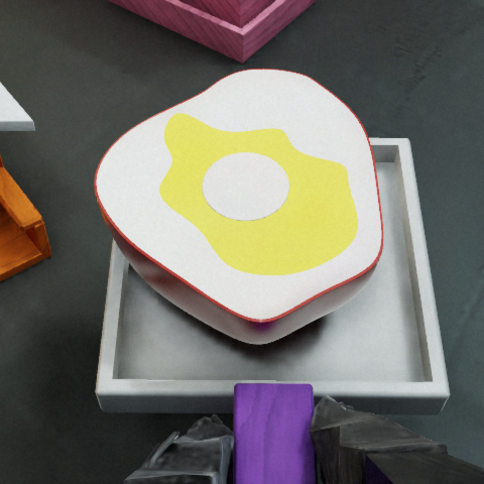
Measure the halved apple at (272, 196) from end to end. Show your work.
Physical span ≈ 5.0 cm
Opposite edges: (136, 271), (370, 144)
Span in the image = √((370 − 136)² + (271 − 144)²) = 266 px
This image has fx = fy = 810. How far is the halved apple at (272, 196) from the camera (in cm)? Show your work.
Distance from the camera = focal length × physical span / span in the image = 810 × 5.0 / 266 = 15.2 cm
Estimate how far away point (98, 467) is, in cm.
18.7
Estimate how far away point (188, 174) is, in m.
0.150
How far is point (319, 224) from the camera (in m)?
0.143
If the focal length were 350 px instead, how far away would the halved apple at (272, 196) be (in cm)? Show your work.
Distance from the camera = focal length × physical span / span in the image = 350 × 5.0 / 266 = 6.6 cm
